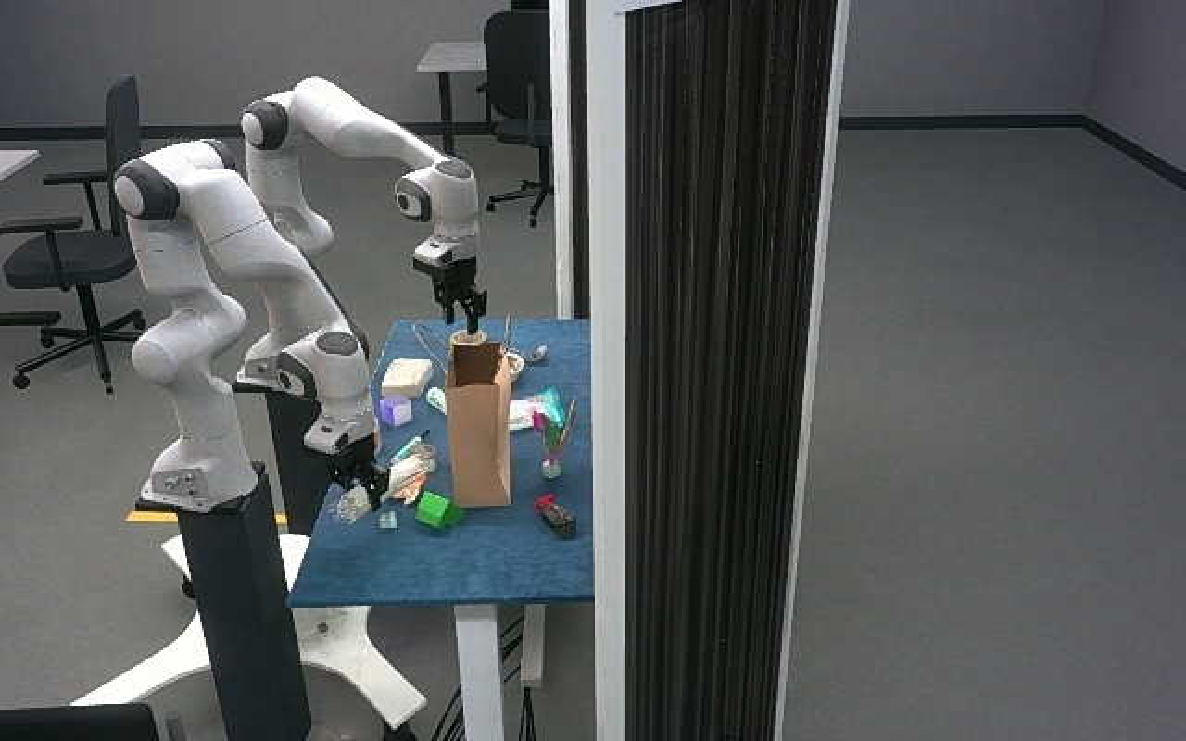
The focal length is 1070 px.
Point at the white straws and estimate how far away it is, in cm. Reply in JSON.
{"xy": [408, 469], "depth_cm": 204.9}
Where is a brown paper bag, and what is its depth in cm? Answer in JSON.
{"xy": [473, 469], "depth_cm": 208.5}
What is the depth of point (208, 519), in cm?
213.5
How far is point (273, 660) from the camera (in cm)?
230.3
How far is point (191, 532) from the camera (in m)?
2.153
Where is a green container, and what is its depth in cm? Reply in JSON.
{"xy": [430, 514], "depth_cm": 204.0}
